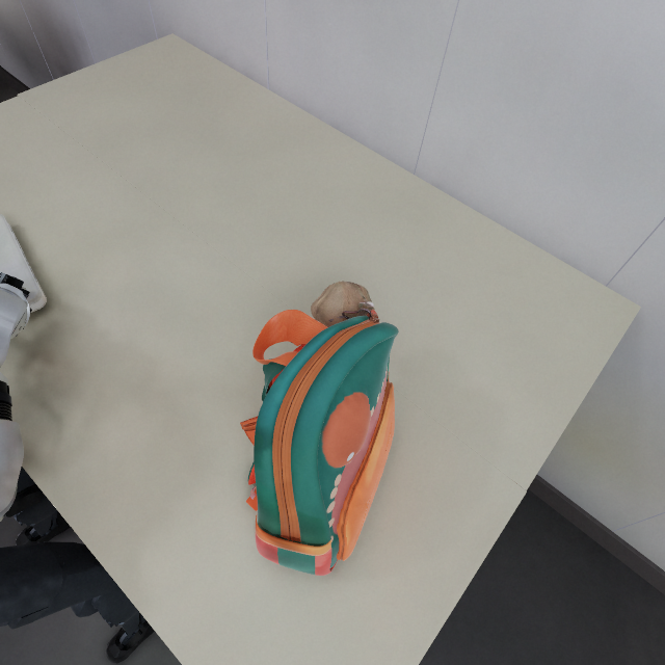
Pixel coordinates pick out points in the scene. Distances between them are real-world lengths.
The estimated distance from point <640, 416> to point <121, 210> is 104.7 cm.
The z-distance from the camera to point <512, 520> is 130.6 cm.
The distance from point <411, 443> to point <202, 581> is 29.8 cm.
Comparing how far point <121, 210> and point <411, 443> are from the camera, the farther is point <121, 210>.
Between point <243, 68> and point <202, 581>, the one lying at greater depth is point <243, 68>.
The estimated distance from point <512, 520> to point <243, 68> is 133.6 cm.
